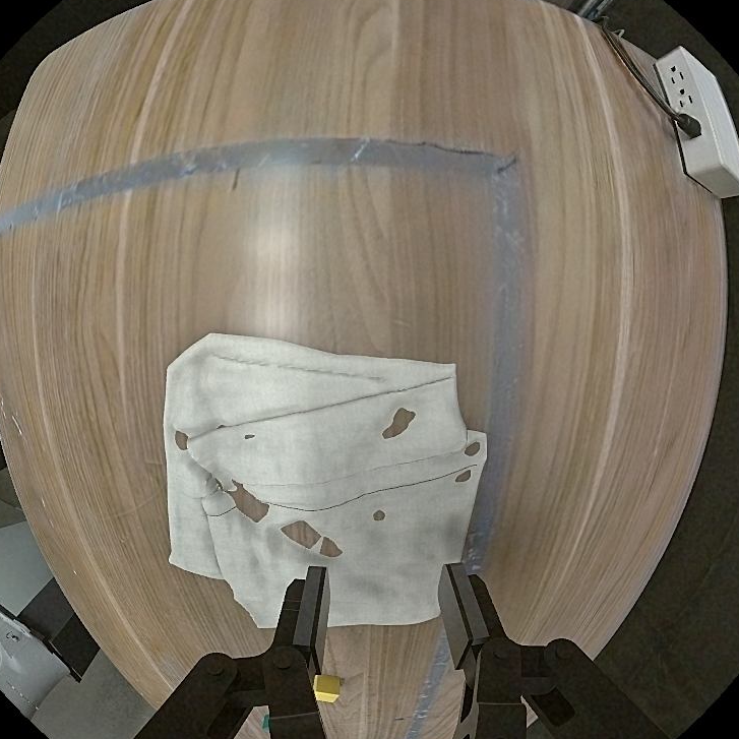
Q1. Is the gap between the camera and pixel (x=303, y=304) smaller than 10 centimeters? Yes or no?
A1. No

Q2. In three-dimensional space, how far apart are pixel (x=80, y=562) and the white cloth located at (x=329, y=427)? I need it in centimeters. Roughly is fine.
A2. 33 centimeters

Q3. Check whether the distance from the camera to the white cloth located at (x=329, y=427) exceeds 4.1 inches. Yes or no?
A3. Yes

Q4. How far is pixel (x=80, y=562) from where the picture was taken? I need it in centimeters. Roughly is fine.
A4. 21 centimeters

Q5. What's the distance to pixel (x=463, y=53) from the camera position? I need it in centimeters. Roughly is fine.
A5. 15 centimeters

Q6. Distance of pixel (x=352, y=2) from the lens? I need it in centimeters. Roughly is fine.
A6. 13 centimeters

